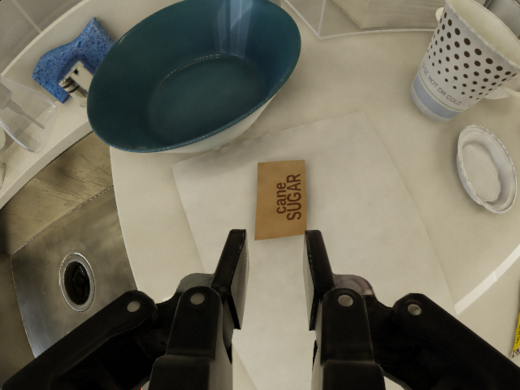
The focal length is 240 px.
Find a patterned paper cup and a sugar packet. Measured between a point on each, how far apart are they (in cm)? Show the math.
Patterned paper cup: pixel (461, 42), depth ~ 10.9 cm
Sugar packet: pixel (275, 198), depth ~ 17.7 cm
Difference in the image plane ~ 17.4 cm
Depth difference = 17.7 - 10.9 = 6.8 cm
Straight-line distance = sqrt(difference in the image plane**2 + depth difference**2) = sqrt(17.4**2 + 6.8**2) = 18.7 cm
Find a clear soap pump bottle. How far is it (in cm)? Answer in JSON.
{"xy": [30, 106], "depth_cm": 15.7}
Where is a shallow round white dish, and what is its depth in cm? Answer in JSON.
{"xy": [496, 173], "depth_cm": 18.8}
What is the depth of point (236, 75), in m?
0.209
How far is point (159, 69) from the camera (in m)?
0.197
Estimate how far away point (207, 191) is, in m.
0.182
